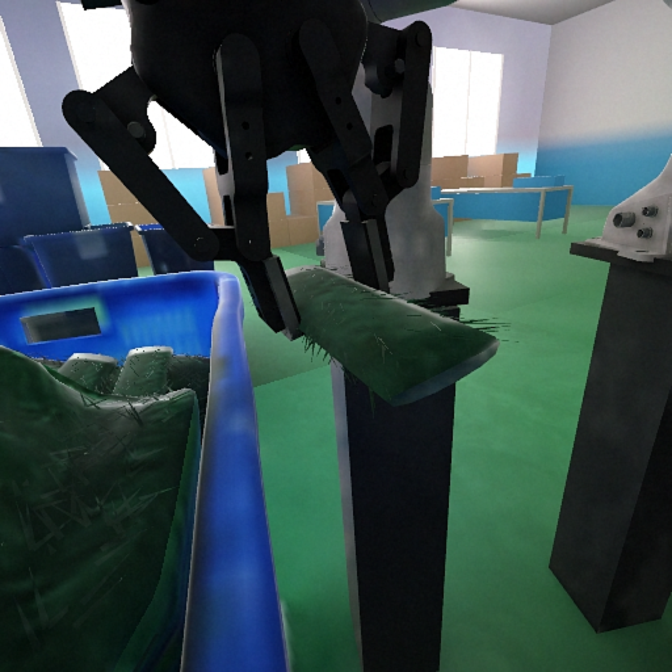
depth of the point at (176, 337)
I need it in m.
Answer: 0.540 meters
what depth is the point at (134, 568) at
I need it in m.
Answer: 0.129 meters
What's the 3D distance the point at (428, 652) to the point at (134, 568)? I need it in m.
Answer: 0.760 meters
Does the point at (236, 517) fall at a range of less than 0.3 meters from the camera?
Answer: Yep
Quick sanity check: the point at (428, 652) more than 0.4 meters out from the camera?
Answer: Yep
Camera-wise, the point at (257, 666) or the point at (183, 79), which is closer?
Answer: The point at (257, 666)
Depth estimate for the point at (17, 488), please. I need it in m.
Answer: 0.140 meters
